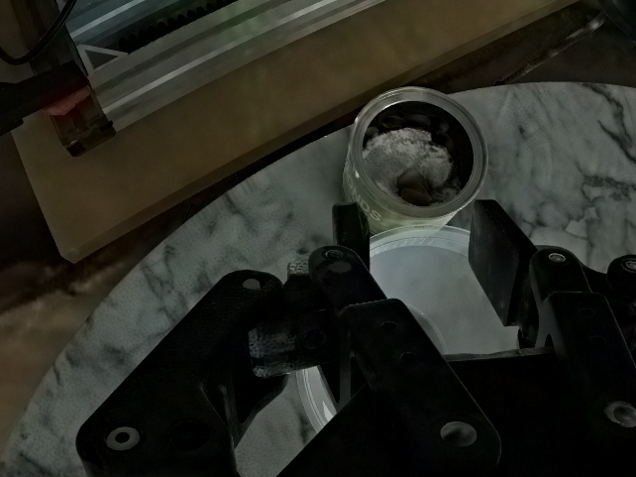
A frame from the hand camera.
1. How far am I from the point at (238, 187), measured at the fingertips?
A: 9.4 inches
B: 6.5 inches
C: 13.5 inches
A
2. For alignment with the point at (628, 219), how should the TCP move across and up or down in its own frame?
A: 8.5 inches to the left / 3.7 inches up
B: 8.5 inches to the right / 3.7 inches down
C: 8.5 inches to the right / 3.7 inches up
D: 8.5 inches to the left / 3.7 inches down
B
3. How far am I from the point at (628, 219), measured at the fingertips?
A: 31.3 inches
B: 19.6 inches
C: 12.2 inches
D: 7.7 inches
C
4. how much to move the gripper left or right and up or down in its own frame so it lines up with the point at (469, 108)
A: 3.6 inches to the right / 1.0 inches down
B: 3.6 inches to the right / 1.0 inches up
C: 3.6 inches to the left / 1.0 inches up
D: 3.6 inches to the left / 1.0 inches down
A
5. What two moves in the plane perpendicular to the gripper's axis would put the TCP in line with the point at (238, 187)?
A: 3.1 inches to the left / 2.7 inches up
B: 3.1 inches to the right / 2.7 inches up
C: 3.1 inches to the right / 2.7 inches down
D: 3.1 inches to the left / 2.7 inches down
D
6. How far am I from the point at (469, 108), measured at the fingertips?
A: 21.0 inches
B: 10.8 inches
B
